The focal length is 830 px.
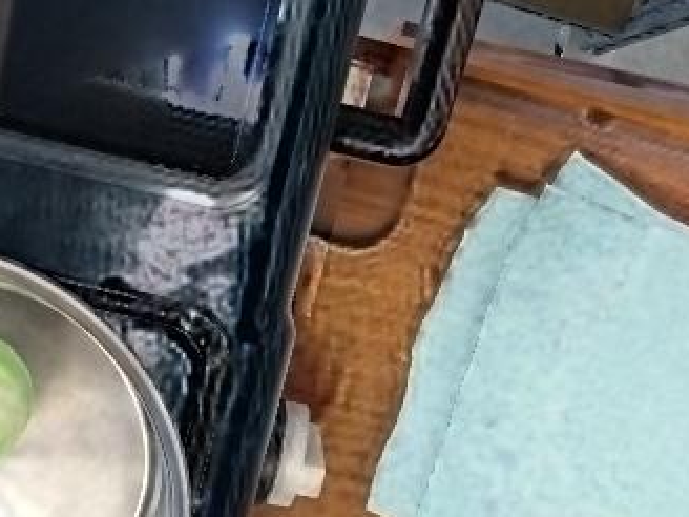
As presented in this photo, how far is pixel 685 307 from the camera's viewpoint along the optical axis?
0.240 m

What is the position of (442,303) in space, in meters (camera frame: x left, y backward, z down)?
(-0.025, -0.232, 0.014)

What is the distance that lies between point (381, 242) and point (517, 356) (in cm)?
4.9

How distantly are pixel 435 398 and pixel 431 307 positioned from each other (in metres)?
0.026

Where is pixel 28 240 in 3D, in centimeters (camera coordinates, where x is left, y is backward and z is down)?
(7.0, -17.6, -0.3)

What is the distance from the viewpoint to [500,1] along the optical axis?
78.0cm

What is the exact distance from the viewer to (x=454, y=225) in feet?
0.767

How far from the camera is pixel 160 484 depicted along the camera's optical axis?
0.570 ft

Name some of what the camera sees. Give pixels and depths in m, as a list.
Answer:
- folded cloth [572,427]: 0.239 m

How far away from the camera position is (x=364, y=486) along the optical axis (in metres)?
0.237

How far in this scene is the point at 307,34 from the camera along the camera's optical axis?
0.594 ft

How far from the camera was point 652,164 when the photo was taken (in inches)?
9.43

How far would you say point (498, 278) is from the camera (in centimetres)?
23.2

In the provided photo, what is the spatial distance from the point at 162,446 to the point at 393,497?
0.107m

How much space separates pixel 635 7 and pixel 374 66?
622 millimetres
